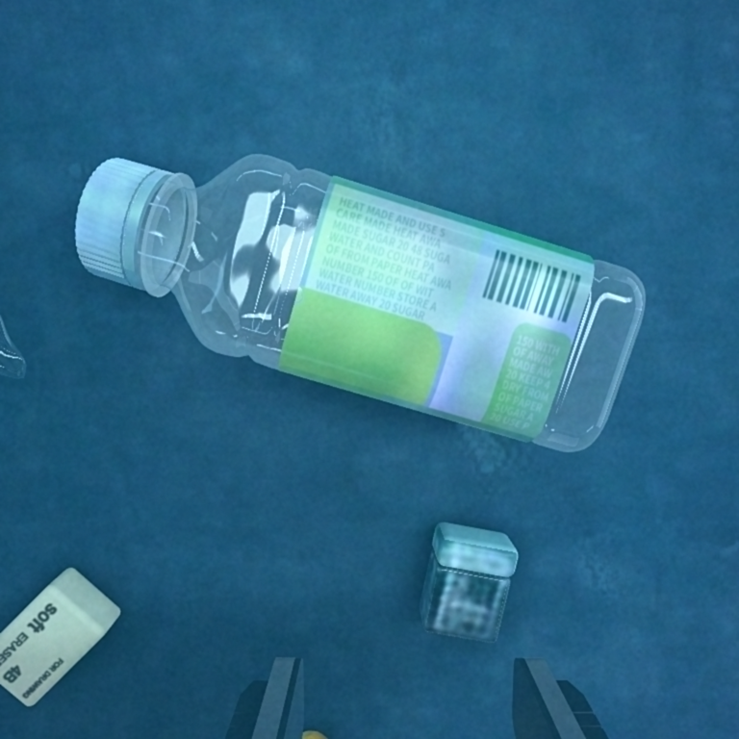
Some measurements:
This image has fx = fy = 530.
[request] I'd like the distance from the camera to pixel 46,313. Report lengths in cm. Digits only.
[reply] 18.9
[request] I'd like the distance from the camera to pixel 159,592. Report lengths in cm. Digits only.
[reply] 20.2
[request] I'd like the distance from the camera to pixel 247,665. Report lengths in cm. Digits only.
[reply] 20.6
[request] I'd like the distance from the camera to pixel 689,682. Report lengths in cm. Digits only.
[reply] 21.1
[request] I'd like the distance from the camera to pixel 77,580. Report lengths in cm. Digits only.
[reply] 19.4
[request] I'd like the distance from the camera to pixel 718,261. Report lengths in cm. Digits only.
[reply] 19.3
